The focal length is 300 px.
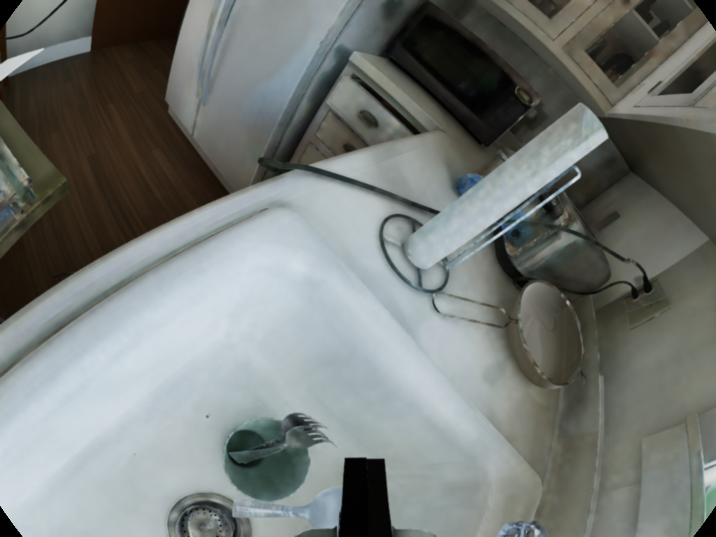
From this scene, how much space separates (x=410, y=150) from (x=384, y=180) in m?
0.171

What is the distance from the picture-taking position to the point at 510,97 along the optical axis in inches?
31.15

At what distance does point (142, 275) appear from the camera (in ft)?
0.651

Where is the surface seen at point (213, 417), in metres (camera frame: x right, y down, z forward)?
(-0.191, 0.197, 0.326)

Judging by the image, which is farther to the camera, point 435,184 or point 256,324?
point 435,184

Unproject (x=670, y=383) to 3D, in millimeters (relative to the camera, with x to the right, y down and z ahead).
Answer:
(527, 194, 269)

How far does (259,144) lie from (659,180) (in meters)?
1.414

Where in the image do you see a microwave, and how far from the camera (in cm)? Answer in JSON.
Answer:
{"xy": [435, 47], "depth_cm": 82.9}

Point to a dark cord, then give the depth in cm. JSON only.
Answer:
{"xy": [271, 167], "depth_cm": 35.6}

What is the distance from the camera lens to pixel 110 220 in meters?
0.957

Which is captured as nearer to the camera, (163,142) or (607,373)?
(607,373)

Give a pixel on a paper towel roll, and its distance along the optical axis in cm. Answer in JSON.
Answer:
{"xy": [540, 167], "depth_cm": 24.3}

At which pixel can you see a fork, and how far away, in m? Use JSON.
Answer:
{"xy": [294, 435], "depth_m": 0.254}

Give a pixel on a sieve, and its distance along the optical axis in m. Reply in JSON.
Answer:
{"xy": [542, 345], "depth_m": 0.465}

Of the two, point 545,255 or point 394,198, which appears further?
point 545,255

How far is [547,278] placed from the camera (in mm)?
515

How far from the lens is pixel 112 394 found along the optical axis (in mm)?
183

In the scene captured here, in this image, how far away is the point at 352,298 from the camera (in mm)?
285

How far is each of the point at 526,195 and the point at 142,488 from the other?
0.566 m

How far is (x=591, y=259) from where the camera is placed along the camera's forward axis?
45.3 centimetres

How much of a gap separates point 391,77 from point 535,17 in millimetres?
600

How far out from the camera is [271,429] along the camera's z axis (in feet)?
0.974
